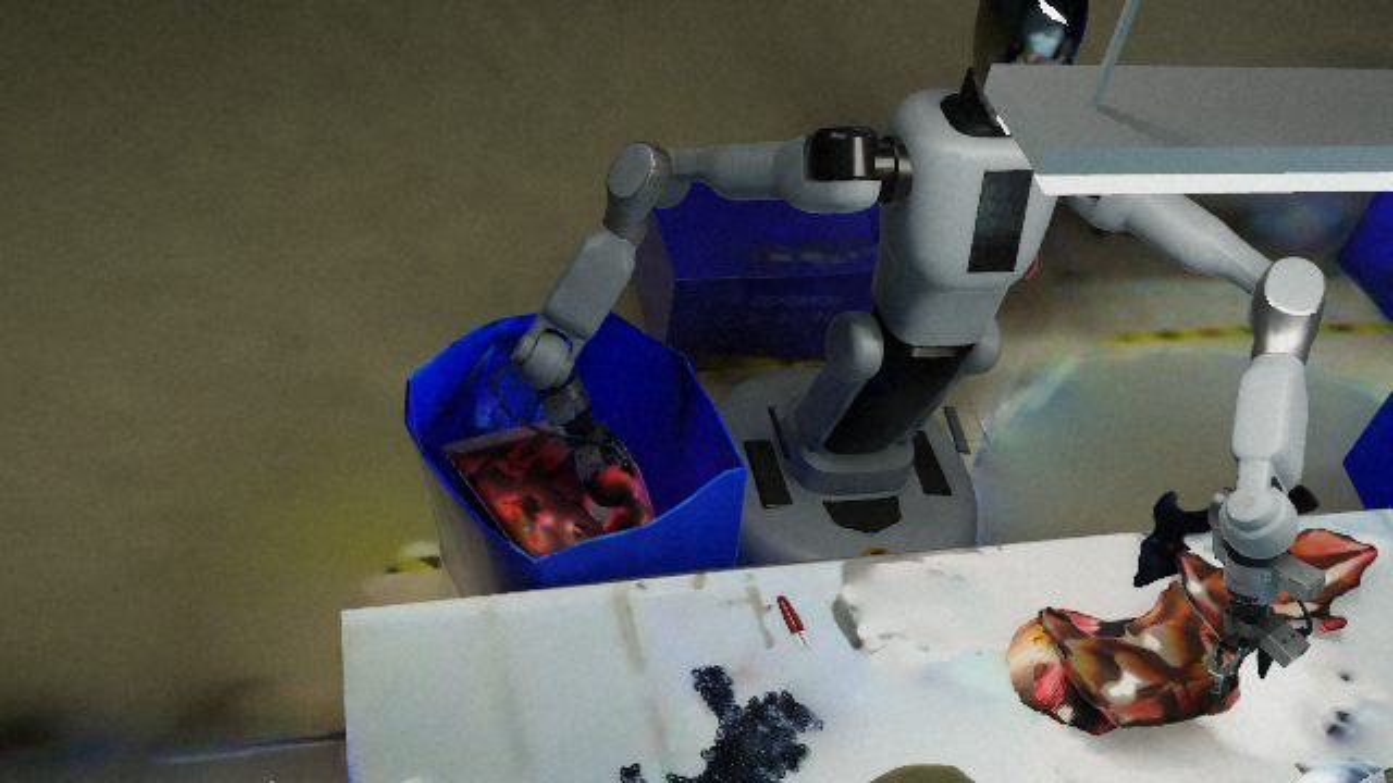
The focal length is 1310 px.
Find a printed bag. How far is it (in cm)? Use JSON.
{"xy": [1034, 668], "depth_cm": 195.7}
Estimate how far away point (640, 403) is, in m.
2.43
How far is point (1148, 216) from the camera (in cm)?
196.8
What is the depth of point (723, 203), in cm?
315.0
